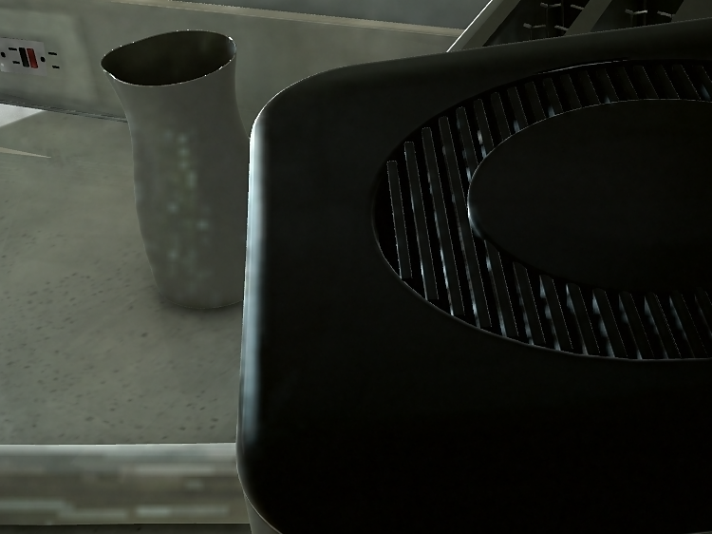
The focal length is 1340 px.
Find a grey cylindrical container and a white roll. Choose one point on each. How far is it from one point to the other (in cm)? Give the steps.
Grey cylindrical container: pixel (195, 137), depth ≈ 79.9 cm
White roll: pixel (117, 488), depth ≈ 67.9 cm
Offset across the image ≈ 19.2 cm
Depth offset = 79.9 - 67.9 = 12.0 cm
Distance = √(offset across the image² + depth offset²) = √(19.2² + 12.0²) = 22.6 cm
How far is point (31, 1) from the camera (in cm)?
107.6
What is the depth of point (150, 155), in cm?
81.0
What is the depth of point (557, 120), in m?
0.304
